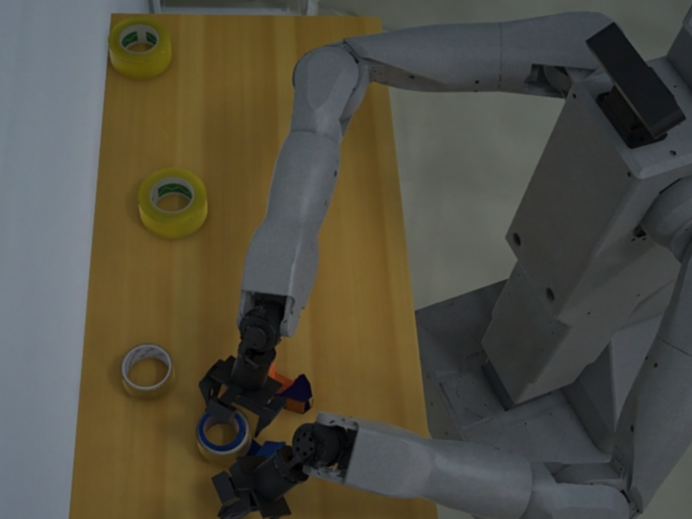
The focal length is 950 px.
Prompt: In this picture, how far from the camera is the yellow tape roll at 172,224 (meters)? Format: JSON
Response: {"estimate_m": 1.75}

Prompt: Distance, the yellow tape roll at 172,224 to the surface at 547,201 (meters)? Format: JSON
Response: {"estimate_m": 0.68}

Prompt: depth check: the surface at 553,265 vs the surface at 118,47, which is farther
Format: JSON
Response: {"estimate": "surface at 118,47"}

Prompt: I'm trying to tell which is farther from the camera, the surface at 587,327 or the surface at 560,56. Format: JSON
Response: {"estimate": "surface at 587,327"}

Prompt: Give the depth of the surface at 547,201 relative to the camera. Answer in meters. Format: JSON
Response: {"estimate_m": 1.57}

